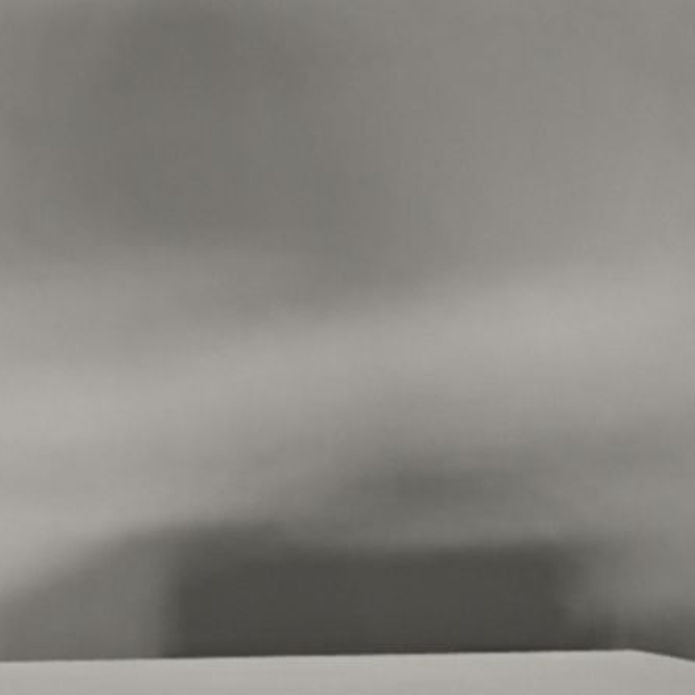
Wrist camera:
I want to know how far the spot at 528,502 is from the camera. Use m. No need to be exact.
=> Looks like 0.14 m.
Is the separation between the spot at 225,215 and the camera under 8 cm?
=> no
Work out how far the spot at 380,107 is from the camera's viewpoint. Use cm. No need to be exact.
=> 15 cm or so.
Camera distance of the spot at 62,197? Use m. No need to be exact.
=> Around 0.15 m.
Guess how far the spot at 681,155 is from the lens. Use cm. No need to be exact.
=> 15 cm.
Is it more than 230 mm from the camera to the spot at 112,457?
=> no
